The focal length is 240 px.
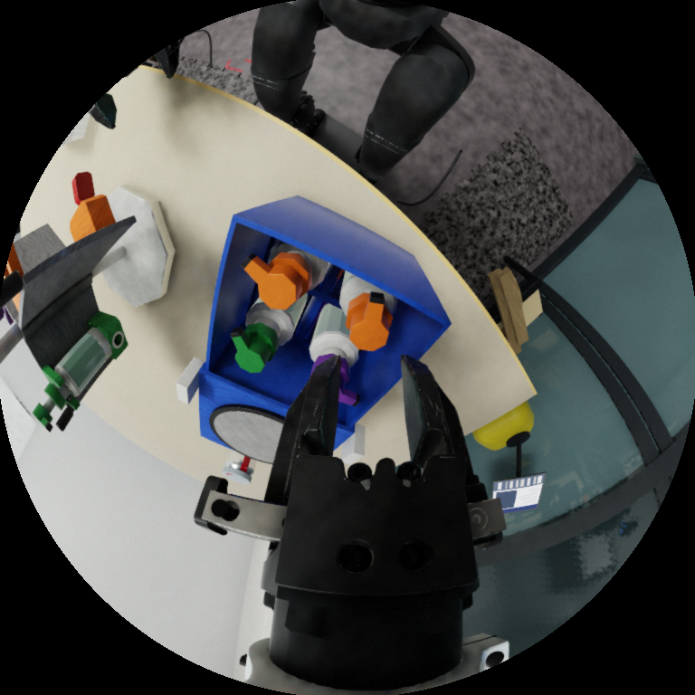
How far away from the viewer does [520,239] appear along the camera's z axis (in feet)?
2.689

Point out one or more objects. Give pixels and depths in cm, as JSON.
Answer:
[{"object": "pump bottle", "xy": [75, 372], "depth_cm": 12.5}, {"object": "stand", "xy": [145, 243], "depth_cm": 18.8}, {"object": "round disc", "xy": [246, 435], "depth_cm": 19.4}]

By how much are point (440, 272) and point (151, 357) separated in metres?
0.462

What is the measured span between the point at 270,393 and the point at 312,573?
0.514ft

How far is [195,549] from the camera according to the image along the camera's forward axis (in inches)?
31.66

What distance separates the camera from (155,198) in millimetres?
171

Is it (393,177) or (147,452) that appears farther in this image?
(147,452)

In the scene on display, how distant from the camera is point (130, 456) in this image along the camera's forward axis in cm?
87.7

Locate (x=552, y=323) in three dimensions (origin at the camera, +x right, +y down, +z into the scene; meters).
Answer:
(0.836, -0.098, 0.735)

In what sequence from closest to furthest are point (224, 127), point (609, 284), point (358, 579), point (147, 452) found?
point (358, 579)
point (224, 127)
point (609, 284)
point (147, 452)

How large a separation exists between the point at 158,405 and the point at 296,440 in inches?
22.45

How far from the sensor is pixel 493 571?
41.4 centimetres

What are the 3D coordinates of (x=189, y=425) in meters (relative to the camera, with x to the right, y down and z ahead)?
(-0.374, 0.185, 0.467)

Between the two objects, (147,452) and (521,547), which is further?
(147,452)

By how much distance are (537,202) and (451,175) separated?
0.431 m

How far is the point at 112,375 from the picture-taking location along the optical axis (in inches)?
15.34

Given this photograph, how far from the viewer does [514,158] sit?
0.601 m

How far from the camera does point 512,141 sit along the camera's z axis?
0.554 metres
